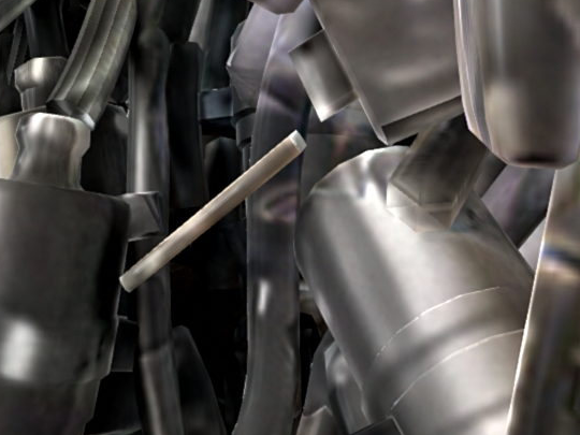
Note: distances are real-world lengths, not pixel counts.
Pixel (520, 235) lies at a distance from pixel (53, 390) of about 5.9cm.
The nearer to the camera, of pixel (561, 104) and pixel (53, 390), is pixel (561, 104).
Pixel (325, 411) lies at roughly 12.4cm from the camera.
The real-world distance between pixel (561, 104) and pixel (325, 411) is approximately 7.8cm.
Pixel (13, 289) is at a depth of 12.2cm.
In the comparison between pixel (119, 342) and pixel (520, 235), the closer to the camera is pixel (520, 235).
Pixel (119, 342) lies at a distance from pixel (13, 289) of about 2.0cm.
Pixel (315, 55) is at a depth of 9.1cm.
